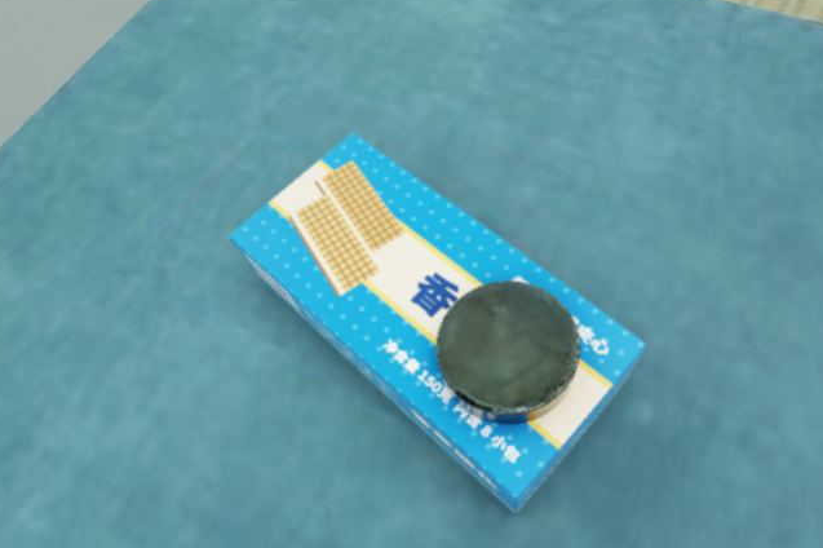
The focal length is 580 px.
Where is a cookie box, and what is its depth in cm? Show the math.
Position in the image: (331, 238)
Endpoints: (368, 379), (498, 235)
Size in pixels = sqrt((498 - 368)^2 + (379 - 235)^2) = 194 px
Physical size ≈ 10.0 cm
Distance from the camera = focal length * physical size / size in pixels = 580 * 10.0 / 194 = 29.9 cm
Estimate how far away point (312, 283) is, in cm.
30.0
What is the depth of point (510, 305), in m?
0.27
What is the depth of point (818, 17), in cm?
91.1
